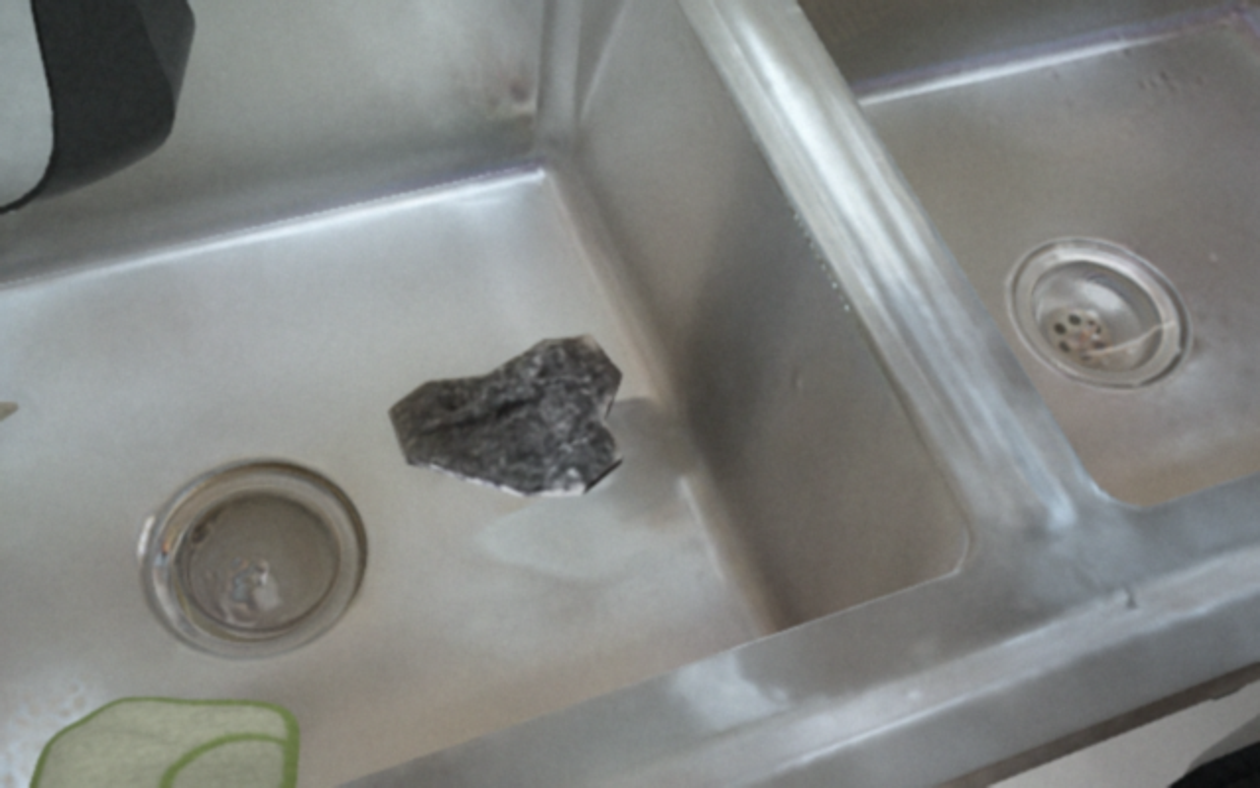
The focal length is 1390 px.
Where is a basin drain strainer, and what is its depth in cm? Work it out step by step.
Position in the image: (290, 546)
Edges: (202, 616), (316, 502)
Apparent span = √((316 - 202)² + (616 - 502)²) = 161 px
True span ≈ 8.5 cm
Depth = focal length · true span / apparent span = 1390 · 8.5 / 161 = 73.4 cm
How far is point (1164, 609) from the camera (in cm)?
48.4
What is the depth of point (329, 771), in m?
0.664
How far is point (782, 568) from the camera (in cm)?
68.3
